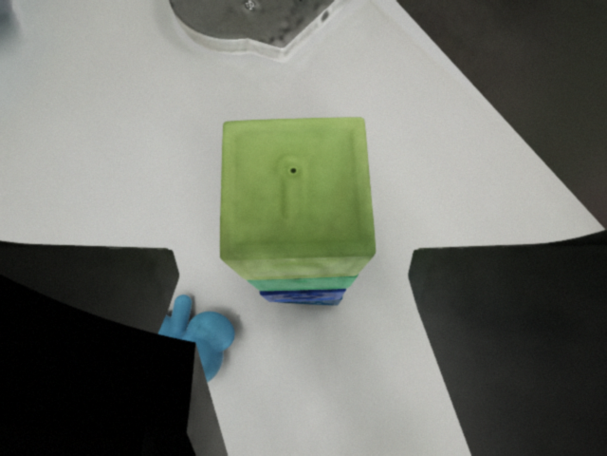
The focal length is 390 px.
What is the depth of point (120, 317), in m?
0.088
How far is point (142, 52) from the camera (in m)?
0.409
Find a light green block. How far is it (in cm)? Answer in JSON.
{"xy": [309, 216], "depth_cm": 13.8}
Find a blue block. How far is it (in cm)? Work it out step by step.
Position in the image: (303, 297)
Edge pixels: (262, 296), (343, 294)
Size in pixels = sqrt((343 - 262)^2 + (296 - 294)^2) = 81 px
True size: about 5.2 cm
Distance from the camera = focal length * true size / size in pixels = 390 * 5.2 / 81 = 25.0 cm
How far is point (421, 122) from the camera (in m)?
0.381
